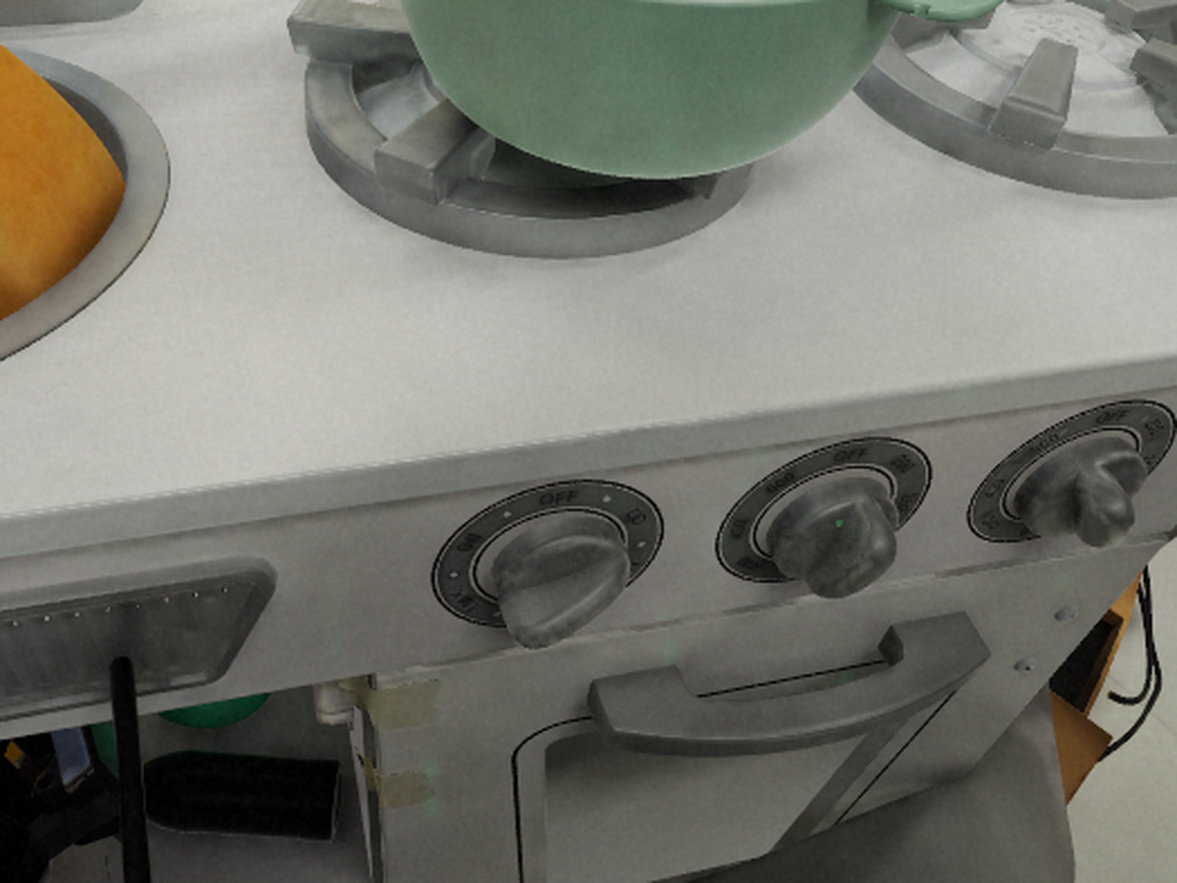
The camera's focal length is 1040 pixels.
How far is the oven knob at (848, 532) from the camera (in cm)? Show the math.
Physical span ≈ 3.3 cm
Endpoints: (778, 569), (896, 509)
Span in pixels = √((896 − 778)² + (569 − 509)²) = 132 px
Distance from the camera = focal length × physical span ÷ span in pixels = 1040 × 3.3 ÷ 132 = 26.0 cm
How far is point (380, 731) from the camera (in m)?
0.30
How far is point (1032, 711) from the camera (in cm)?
45.2
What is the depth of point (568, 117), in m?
0.21
